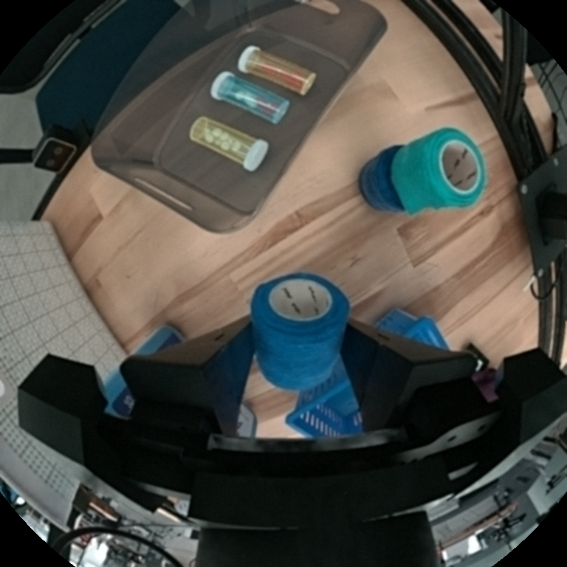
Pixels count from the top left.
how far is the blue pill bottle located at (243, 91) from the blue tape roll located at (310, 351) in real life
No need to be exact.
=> 19 cm
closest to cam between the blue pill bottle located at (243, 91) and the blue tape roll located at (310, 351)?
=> The blue tape roll
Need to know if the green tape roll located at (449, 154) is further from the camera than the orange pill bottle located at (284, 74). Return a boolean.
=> False
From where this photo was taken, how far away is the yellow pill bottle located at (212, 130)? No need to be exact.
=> 16 cm
